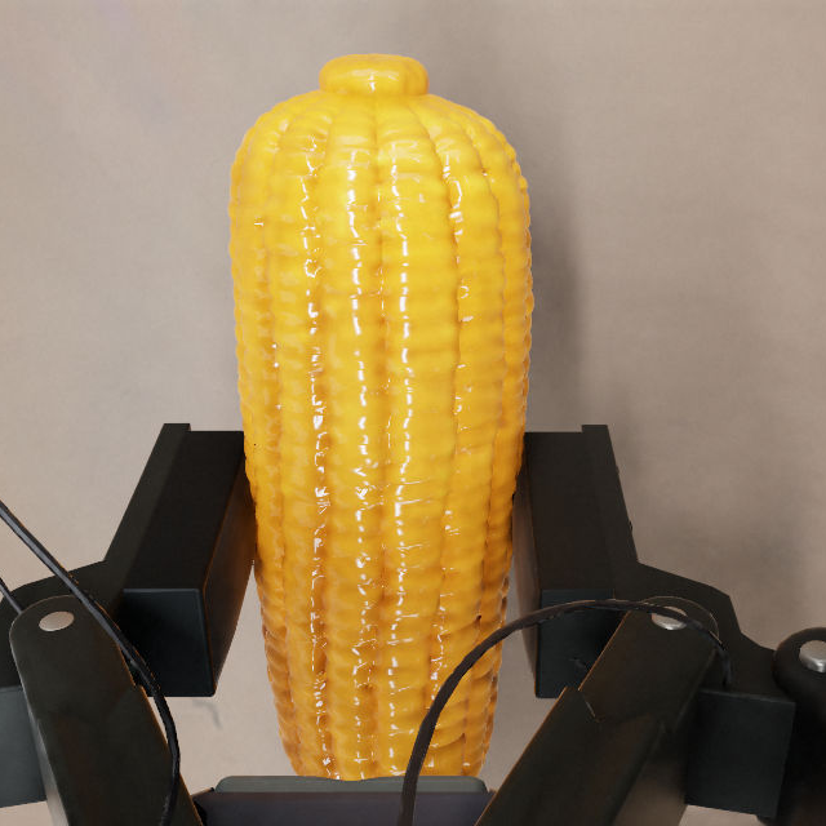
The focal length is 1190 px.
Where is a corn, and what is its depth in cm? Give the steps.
Location: (412, 558)
Edges: (242, 424), (526, 407)
Apparent span = sqrt((526 - 242)^2 + (424 - 407)^2) = 285 px
True span: about 4.4 cm
Distance from the camera = focal length * true span / apparent span = 1190 * 4.4 / 285 = 18.4 cm
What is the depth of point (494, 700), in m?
0.207
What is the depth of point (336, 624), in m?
0.184
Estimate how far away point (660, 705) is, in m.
0.139
